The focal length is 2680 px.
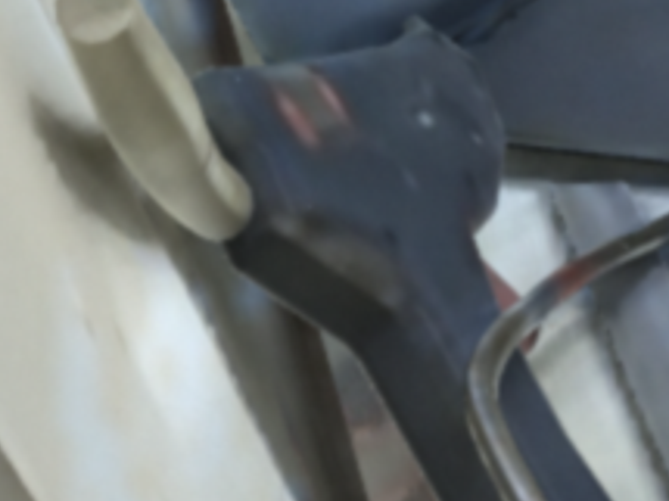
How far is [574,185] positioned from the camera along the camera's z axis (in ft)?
1.65

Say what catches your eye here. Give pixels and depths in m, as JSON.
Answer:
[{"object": "hot glue gun", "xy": [374, 154], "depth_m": 0.445}]

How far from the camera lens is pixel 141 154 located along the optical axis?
0.32 metres

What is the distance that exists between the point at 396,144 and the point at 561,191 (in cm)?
5.9

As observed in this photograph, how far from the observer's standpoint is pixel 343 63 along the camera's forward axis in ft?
1.50

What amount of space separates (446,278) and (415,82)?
51 millimetres

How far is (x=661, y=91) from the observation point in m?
0.51

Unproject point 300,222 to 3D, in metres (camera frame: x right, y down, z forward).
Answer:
(-0.005, -0.004, 0.415)

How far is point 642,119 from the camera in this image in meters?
0.50

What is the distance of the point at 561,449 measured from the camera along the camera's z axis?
1.401 ft

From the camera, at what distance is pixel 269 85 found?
433 mm

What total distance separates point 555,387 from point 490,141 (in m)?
0.05

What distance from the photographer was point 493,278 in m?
0.46

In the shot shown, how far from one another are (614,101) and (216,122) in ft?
0.37

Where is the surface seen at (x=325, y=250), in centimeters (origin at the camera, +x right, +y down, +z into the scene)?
(-0.1, 0.0, 41.8)
